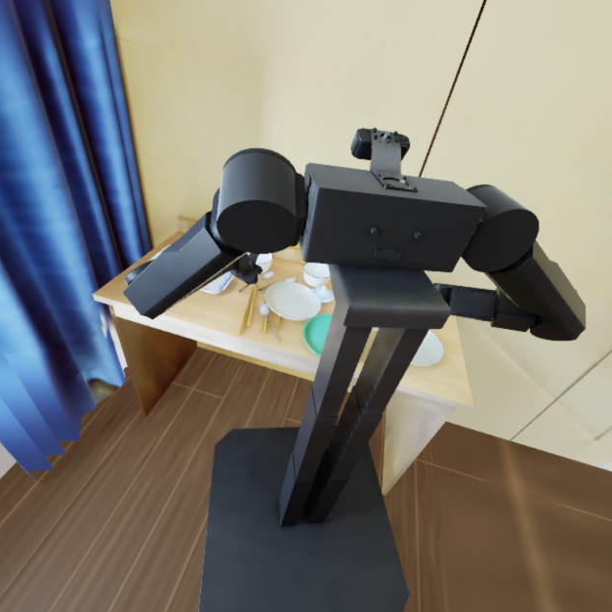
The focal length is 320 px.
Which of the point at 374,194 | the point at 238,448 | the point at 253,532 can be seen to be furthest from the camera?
the point at 238,448

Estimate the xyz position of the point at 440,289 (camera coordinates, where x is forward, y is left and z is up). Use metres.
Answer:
(0.815, -0.346, 0.043)

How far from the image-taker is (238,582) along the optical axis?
0.908 meters

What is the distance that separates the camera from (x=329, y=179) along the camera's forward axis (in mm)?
449

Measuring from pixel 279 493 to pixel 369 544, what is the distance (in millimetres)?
328

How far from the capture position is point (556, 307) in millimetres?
653

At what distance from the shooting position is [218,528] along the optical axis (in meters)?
0.997

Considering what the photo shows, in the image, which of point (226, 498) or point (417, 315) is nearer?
point (417, 315)

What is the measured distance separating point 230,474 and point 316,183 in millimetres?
1066

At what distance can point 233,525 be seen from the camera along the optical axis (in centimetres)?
100.9

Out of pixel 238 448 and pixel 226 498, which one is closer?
pixel 226 498

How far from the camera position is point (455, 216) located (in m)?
0.468

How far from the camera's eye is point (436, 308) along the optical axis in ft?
1.484

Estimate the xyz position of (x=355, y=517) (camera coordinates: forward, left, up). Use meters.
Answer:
(1.079, -0.169, -0.718)

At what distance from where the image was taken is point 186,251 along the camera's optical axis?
0.537 meters

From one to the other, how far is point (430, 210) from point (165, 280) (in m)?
0.477

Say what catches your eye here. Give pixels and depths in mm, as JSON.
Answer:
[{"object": "off-white plate", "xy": [288, 306], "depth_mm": 1078}]

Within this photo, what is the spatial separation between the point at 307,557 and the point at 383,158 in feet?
3.663
